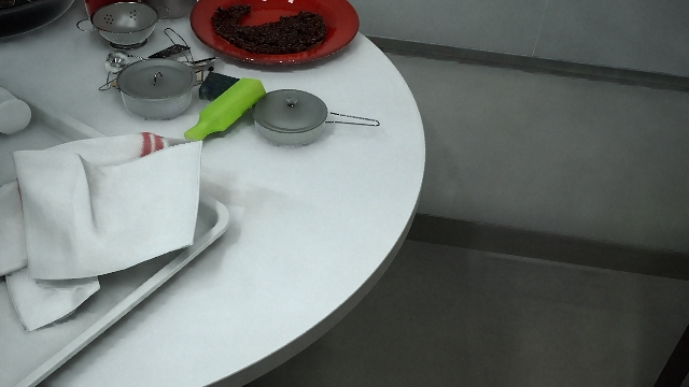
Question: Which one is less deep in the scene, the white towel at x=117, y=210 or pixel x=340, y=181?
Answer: The white towel at x=117, y=210.

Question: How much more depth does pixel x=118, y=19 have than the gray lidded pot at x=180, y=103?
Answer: 6.0 in.

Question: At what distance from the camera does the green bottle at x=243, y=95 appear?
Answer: 36.4 in.

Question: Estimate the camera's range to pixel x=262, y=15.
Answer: 45.8 in.

